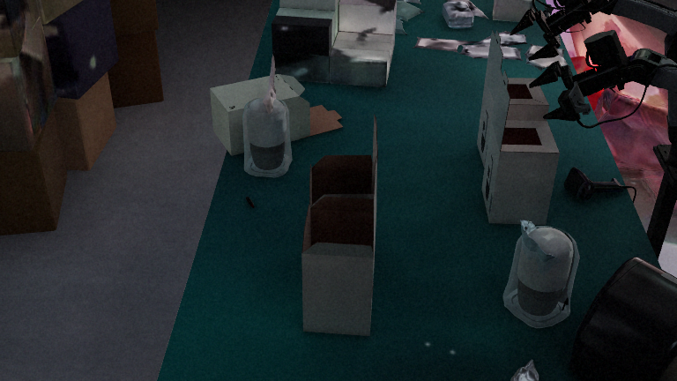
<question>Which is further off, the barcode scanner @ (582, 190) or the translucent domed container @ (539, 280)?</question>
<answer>Probably the barcode scanner.</answer>
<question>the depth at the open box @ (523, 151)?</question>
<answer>It's about 2.06 m away.</answer>
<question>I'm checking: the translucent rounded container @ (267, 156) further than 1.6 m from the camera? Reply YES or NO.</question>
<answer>YES.</answer>
